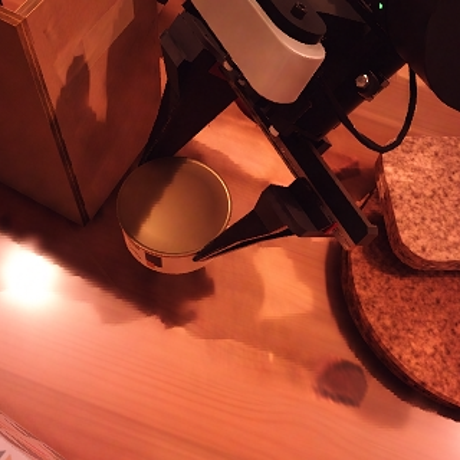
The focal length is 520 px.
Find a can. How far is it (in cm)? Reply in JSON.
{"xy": [177, 199], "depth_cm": 30.9}
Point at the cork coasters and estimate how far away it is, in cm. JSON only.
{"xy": [437, 216], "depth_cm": 35.0}
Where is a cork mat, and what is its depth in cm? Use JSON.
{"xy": [400, 375], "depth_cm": 33.6}
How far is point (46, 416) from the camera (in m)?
0.309
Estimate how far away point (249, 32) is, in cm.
18.7
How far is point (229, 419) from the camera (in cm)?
31.9
